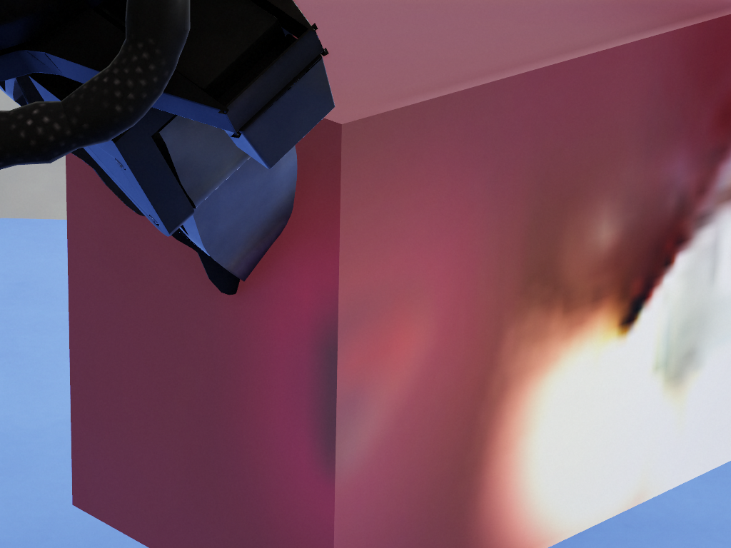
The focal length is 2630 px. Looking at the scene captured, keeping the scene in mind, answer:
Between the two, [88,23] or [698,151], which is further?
[698,151]

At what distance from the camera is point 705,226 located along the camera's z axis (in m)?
0.594

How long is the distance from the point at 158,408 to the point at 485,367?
0.071 m

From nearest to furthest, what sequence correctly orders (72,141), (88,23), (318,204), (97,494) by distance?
(72,141), (88,23), (318,204), (97,494)

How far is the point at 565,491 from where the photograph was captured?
581 millimetres

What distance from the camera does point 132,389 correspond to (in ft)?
1.864

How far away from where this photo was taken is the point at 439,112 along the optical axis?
0.516 m

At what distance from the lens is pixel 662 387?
0.598 m

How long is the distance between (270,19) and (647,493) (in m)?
0.222

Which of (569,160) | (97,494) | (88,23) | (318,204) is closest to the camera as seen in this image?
(88,23)

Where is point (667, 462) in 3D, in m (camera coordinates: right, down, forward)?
(0.070, 0.043, 0.607)

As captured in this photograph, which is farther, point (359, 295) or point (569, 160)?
point (569, 160)

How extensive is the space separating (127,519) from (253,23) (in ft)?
0.624

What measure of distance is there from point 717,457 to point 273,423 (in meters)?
0.136

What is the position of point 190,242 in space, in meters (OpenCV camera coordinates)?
(-0.034, -0.006, 0.510)

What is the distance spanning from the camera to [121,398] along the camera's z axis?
572mm

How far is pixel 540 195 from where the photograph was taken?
546 mm

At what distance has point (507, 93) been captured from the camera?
0.530 m

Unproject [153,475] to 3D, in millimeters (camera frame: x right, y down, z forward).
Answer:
(-46, 44, 569)

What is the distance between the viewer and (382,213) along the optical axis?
1.678 ft

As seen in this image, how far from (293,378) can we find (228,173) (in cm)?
7.1

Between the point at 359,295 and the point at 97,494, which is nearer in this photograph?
the point at 359,295

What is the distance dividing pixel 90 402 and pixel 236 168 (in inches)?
5.11
